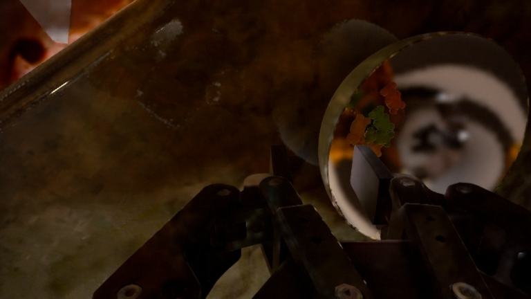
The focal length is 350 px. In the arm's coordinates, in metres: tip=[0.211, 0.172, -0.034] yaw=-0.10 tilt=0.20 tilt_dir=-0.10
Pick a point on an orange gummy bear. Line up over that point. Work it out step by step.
Orange gummy bear: at (359, 122)
Going straight down, the gripper lands at: (283, 123)
Offset right in the image ≈ 0.049 m
Offset up in the image ≈ 0.001 m
Image right, in the arm's axes = (cos(yaw), sin(yaw)) = (cos(-0.10), sin(-0.10)) = (0.995, -0.100)
Image up, in the arm's axes = (-sin(yaw), cos(yaw)) = (0.100, 0.995)
Move = offset right × image right + offset up × image up = 0.049 × (0.995, -0.100) + 0.001 × (0.100, 0.995) = (0.049, -0.004) m
Goal = tip + move = (0.211, 0.172) + (0.049, -0.004) = (0.260, 0.168) m
Length of the move = √(0.049² + (-0.004)²) = 0.049 m
Lined up already (within 0.02 m)? 0.049 ≥ 0.02, so no
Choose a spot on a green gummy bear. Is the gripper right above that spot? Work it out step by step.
Green gummy bear: at (368, 138)
Going straight down, the gripper lands at: (283, 123)
Offset right in the image ≈ 0.057 m
Offset up in the image ≈ -0.010 m
Image right, in the arm's axes = (cos(yaw), sin(yaw)) = (cos(-0.10), sin(-0.10)) = (0.995, -0.100)
Image up, in the arm's axes = (-sin(yaw), cos(yaw)) = (0.100, 0.995)
Move = offset right × image right + offset up × image up = 0.057 × (0.995, -0.100) + (-0.010) × (0.100, 0.995) = (0.056, -0.016) m
Goal = tip + move = (0.211, 0.172) + (0.056, -0.016) = (0.267, 0.156) m
Length of the move = √(0.056² + (-0.016)²) = 0.058 m
Lined up (within 0.02 m)? 0.058 ≥ 0.02, so no
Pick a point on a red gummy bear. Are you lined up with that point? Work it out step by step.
Red gummy bear: at (393, 104)
Going straight down, the gripper lands at: (283, 123)
Offset right in the image ≈ 0.071 m
Offset up in the image ≈ 0.012 m
Image right, in the arm's axes = (cos(yaw), sin(yaw)) = (cos(-0.10), sin(-0.10)) = (0.995, -0.100)
Image up, in the arm's axes = (-sin(yaw), cos(yaw)) = (0.100, 0.995)
Move = offset right × image right + offset up × image up = 0.071 × (0.995, -0.100) + 0.012 × (0.100, 0.995) = (0.072, 0.005) m
Goal = tip + move = (0.211, 0.172) + (0.072, 0.005) = (0.283, 0.177) m
Length of the move = √(0.072² + 0.005²) = 0.072 m
Lined up (within 0.02 m)? 0.072 ≥ 0.02, so no
